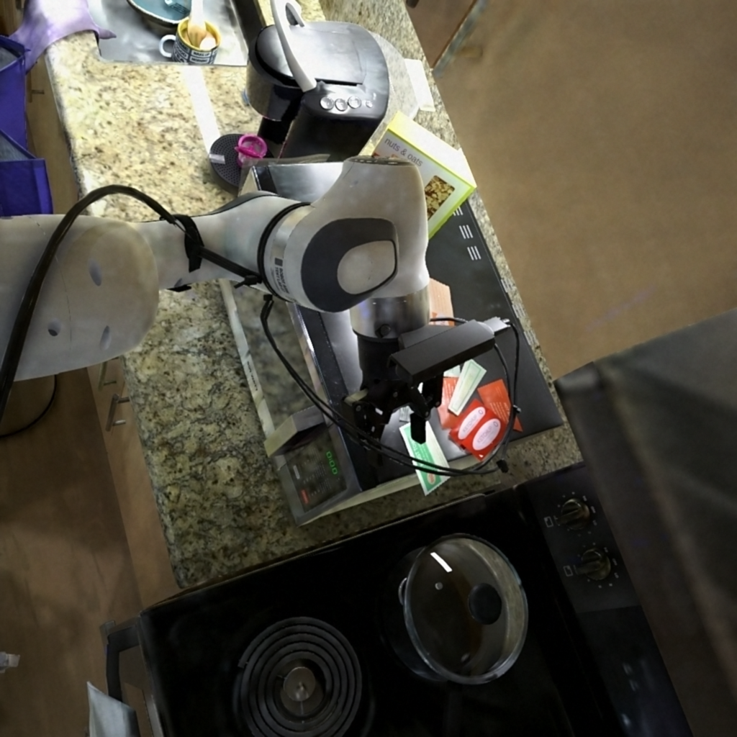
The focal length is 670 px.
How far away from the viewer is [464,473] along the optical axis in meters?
0.700

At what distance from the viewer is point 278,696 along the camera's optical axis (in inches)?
35.76

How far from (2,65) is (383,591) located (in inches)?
39.53

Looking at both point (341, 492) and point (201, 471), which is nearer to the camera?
point (341, 492)

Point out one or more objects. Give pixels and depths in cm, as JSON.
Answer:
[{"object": "cookware", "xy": [474, 617], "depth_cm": 91.4}, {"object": "packet", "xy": [496, 427], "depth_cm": 93.6}]

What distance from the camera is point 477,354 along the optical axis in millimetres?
698

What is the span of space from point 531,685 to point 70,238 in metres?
0.976

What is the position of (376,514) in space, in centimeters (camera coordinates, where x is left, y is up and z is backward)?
(-1.3, -24.6, -113.4)

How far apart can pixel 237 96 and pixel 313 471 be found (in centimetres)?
81.3

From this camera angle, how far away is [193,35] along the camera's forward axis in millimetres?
1427

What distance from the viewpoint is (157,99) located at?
126.1 cm

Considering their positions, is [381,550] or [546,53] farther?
[381,550]

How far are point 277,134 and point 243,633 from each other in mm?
873

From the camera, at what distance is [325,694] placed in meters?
0.933

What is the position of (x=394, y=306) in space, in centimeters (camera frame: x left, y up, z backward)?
(-2.7, 6.3, -68.5)

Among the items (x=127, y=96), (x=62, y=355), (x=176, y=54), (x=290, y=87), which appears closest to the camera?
(x=62, y=355)

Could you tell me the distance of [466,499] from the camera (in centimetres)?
114.9

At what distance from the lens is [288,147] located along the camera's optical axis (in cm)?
111.3
